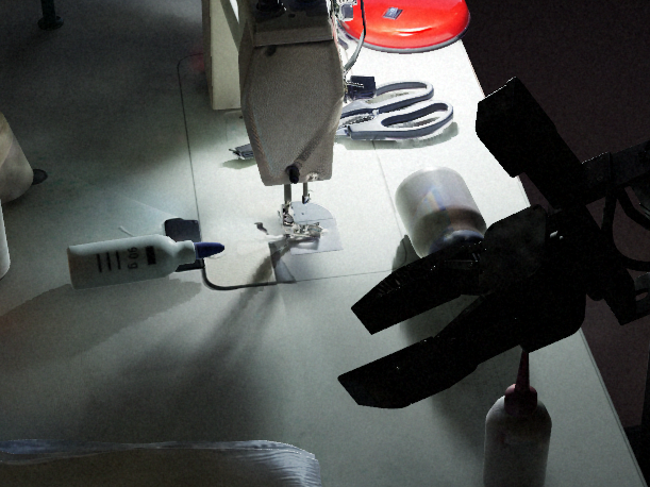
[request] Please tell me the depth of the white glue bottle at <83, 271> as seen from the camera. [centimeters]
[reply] About 142 cm.
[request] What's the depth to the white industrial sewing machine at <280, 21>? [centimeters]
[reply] It's about 134 cm away.
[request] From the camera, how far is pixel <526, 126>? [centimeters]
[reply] The depth is 100 cm.
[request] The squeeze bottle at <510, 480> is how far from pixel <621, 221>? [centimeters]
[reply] Looks like 163 cm.
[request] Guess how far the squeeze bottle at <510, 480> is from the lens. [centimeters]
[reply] The camera is 120 cm from the squeeze bottle at <510, 480>.
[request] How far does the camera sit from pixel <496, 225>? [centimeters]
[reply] Estimated at 111 cm.
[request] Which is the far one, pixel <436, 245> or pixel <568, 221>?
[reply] pixel <436, 245>
